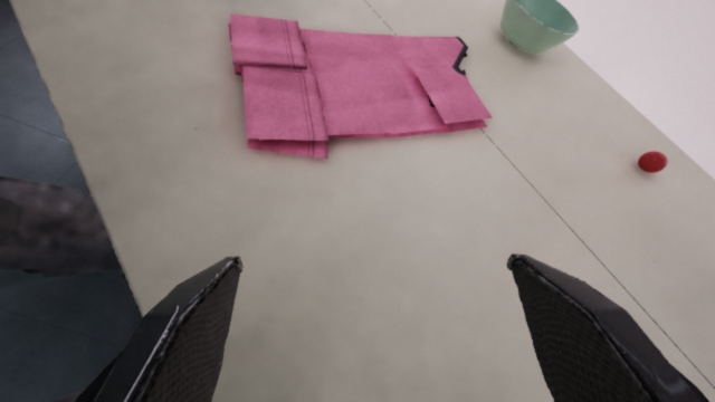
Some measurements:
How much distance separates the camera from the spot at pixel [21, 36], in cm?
~112.8 cm
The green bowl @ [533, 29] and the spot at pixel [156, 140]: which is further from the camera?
the green bowl @ [533, 29]
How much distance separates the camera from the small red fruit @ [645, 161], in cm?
~45.2 cm
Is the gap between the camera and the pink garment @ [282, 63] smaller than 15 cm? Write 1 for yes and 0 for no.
0
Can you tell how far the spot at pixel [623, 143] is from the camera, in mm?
~490 mm
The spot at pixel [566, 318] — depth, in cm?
~6.8 cm
